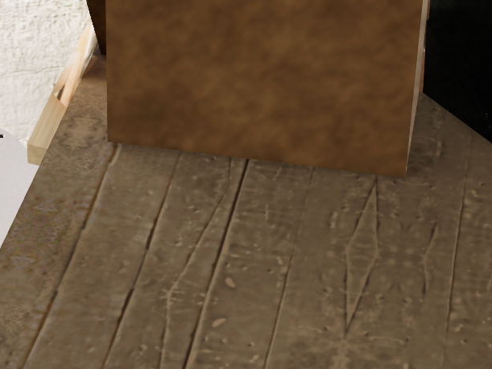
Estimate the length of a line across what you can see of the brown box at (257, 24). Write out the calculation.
True size: about 50.2 cm
Opposite edges: (105, 8), (423, 42)
Size in pixels = sqrt((423 - 105)^2 + (42 - 8)^2) = 320 px
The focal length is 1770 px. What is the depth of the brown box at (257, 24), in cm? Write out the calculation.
Distance from the camera = focal length * true size / size in pixels = 1770 * 50.2 / 320 = 277.7 cm
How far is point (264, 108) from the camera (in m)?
2.848
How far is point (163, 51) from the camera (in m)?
2.817
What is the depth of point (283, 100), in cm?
283.5
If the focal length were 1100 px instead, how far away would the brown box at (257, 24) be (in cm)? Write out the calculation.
Distance from the camera = focal length * true size / size in pixels = 1100 * 50.2 / 320 = 172.6 cm
